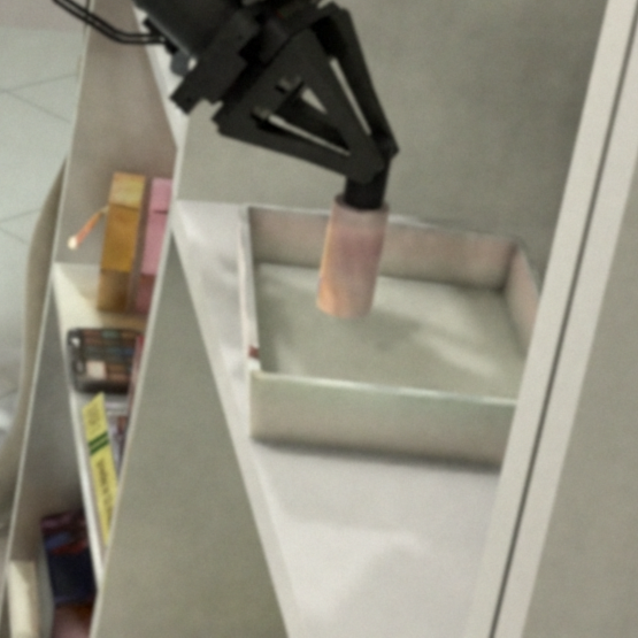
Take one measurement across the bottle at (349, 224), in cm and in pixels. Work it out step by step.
Real size ≈ 3.0 cm
Opposite edges: (328, 221), (386, 230)
Size in pixels = √((386 - 328)² + (230 - 221)²) = 59 px
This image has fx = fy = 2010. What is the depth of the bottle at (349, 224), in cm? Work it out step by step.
Distance = focal length × real size / size in pixels = 2010 × 3.0 / 59 = 102.2 cm
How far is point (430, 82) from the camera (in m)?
1.244
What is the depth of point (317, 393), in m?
0.978
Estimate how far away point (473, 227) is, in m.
1.279
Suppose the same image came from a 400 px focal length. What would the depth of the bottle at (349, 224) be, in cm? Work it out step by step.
Distance = focal length × real size / size in pixels = 400 × 3.0 / 59 = 20.3 cm
